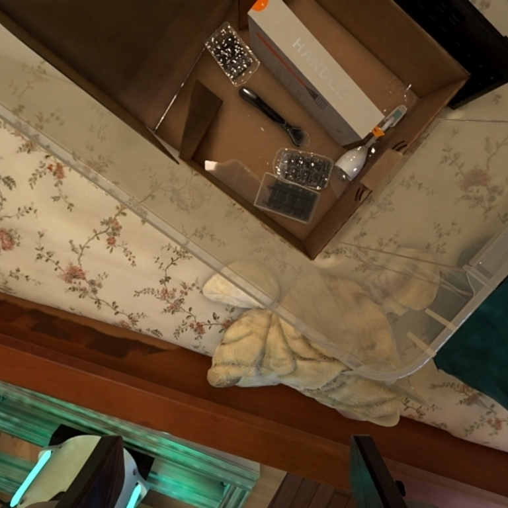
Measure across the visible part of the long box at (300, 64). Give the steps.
Real size ≈ 18.5 cm
Opposite edges: (251, 8), (365, 136)
Size in pixels = √((365 − 251)² + (136 − 8)²) = 171 px
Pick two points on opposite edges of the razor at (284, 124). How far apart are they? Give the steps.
Real size ≈ 12.4 cm
Opposite edges: (242, 87), (308, 145)
Size in pixels = √((308 − 242)² + (145 − 87)²) = 88 px
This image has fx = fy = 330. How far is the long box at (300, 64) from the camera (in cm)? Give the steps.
Depth = focal length × real size / size in pixels = 330 × 18.5 / 171 = 35.7 cm
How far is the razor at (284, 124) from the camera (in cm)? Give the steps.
Depth = focal length × real size / size in pixels = 330 × 12.4 / 88 = 46.5 cm
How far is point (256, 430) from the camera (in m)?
0.467
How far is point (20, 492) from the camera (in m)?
0.450
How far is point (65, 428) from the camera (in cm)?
53.8
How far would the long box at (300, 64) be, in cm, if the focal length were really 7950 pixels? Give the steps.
Depth = focal length × real size / size in pixels = 7950 × 18.5 / 171 = 860.1 cm
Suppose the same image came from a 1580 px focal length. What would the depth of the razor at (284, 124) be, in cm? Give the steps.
Depth = focal length × real size / size in pixels = 1580 × 12.4 / 88 = 222.6 cm
